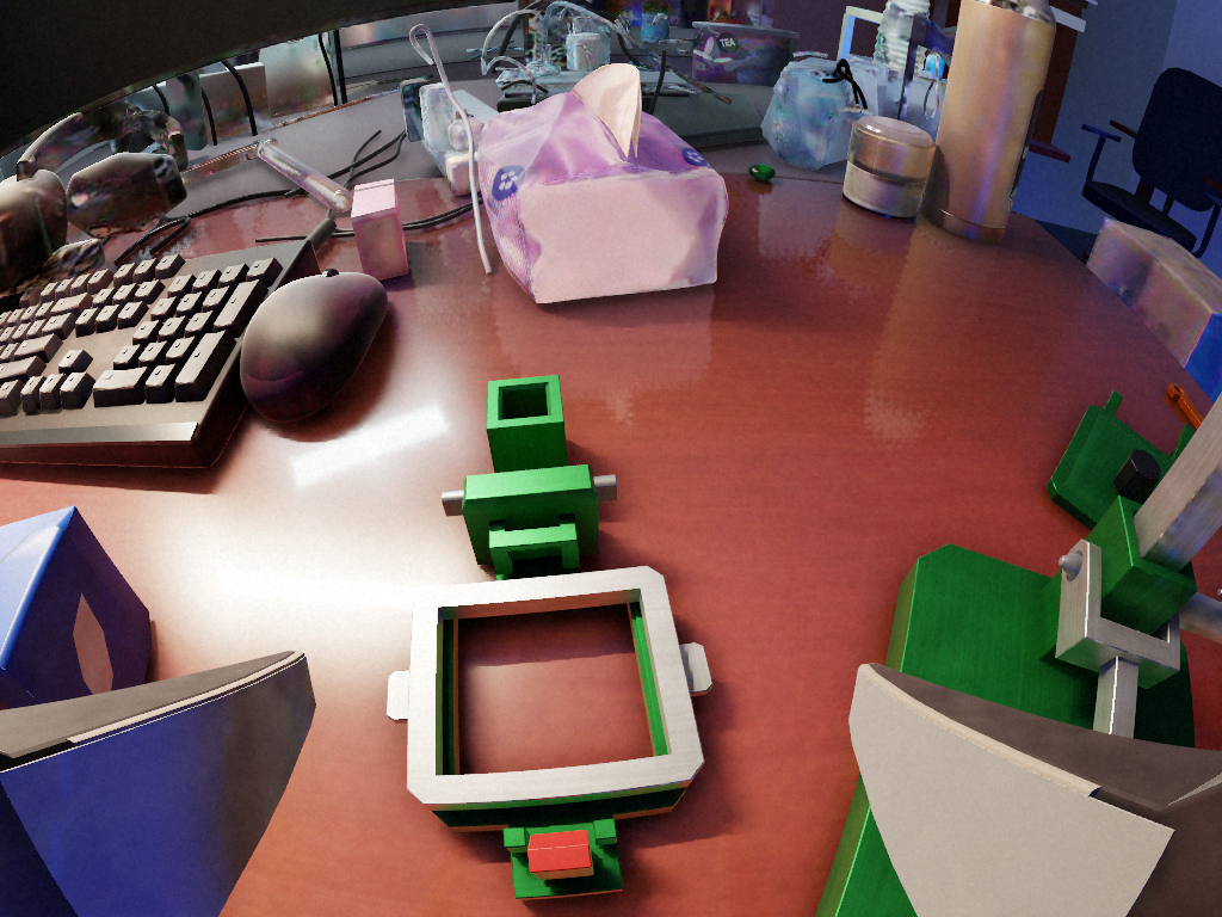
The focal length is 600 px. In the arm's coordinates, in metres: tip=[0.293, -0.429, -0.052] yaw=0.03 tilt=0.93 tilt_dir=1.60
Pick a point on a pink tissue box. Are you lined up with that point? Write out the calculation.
Pink tissue box: at (582, 210)
Spot straight below the gripper: (587, 776)
Gap right in the image ≈ -0.007 m
Gap up in the image ≈ 0.220 m
Image right, in the arm's axes = (cos(yaw), sin(yaw)) = (cos(0.03), sin(0.03)) = (1.000, 0.030)
Image up, in the arm's axes = (-sin(yaw), cos(yaw)) = (-0.030, 1.000)
Move = gap right × image right + gap up × image up = -0.007 × (1.000, 0.030) + 0.220 × (-0.030, 1.000) = (-0.014, 0.220) m
New position = tip + move = (0.293, -0.429) + (-0.014, 0.220) = (0.279, -0.209) m
Distance to move = √((-0.014)² + 0.220²) = 0.220 m
Lined up (within 0.02 m)? 0.220 ≥ 0.02, so no
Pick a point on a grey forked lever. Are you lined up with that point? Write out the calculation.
Grey forked lever: at (1116, 651)
Spot straight below the gripper: (587, 776)
Gap right in the image ≈ 0.125 m
Gap up in the image ≈ 0.004 m
Image right, in the arm's axes = (cos(yaw), sin(yaw)) = (cos(0.03), sin(0.03)) = (1.000, 0.030)
Image up, in the arm's axes = (-sin(yaw), cos(yaw)) = (-0.030, 1.000)
Move = gap right × image right + gap up × image up = 0.125 × (1.000, 0.030) + 0.004 × (-0.030, 1.000) = (0.125, 0.008) m
New position = tip + move = (0.293, -0.429) + (0.125, 0.008) = (0.418, -0.421) m
Distance to move = √(0.125² + 0.008²) = 0.125 m
Lined up (within 0.02 m)? 0.125 ≥ 0.02, so no
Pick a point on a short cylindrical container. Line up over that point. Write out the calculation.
Short cylindrical container: at (906, 152)
Spot straight below the gripper: (587, 776)
Gap right in the image ≈ 0.207 m
Gap up in the image ≈ 0.356 m
Image right, in the arm's axes = (cos(yaw), sin(yaw)) = (cos(0.03), sin(0.03)) = (1.000, 0.030)
Image up, in the arm's axes = (-sin(yaw), cos(yaw)) = (-0.030, 1.000)
Move = gap right × image right + gap up × image up = 0.207 × (1.000, 0.030) + 0.356 × (-0.030, 1.000) = (0.196, 0.362) m
New position = tip + move = (0.293, -0.429) + (0.196, 0.362) = (0.489, -0.067) m
Distance to move = √(0.196² + 0.362²) = 0.412 m
Lined up to begin with (within 0.02 m)? 0.412 ≥ 0.02, so no
